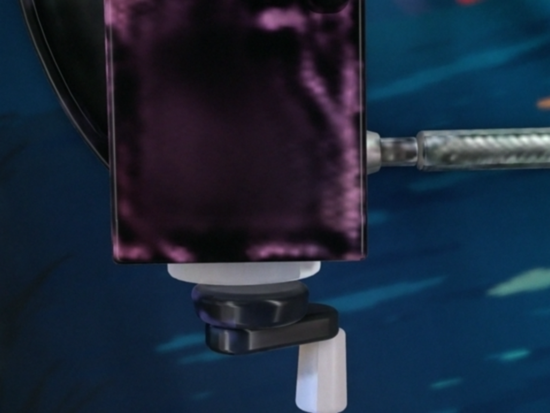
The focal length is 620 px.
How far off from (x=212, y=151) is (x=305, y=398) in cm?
6.6

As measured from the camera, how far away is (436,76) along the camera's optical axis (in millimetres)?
185

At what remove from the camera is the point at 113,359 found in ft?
0.637

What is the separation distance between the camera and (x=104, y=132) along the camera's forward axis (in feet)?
0.542

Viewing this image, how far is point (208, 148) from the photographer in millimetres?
105

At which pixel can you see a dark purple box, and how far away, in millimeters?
[207, 138], 105 millimeters

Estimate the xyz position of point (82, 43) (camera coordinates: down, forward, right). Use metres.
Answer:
(-0.043, 0.165, -0.051)

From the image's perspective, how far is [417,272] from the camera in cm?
19.1

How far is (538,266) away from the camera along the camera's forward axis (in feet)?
0.631

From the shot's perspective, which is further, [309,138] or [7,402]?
[7,402]

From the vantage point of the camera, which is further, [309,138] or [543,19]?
[543,19]

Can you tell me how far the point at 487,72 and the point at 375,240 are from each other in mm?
60

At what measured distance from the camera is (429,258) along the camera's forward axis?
191 mm

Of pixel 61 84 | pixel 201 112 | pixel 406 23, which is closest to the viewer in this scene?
pixel 201 112

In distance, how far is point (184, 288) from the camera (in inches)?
7.58

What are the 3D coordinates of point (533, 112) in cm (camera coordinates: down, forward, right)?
(-2.8, 18.7, 7.8)

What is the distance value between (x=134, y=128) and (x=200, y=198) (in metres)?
0.016

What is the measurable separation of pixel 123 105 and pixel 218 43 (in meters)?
0.019
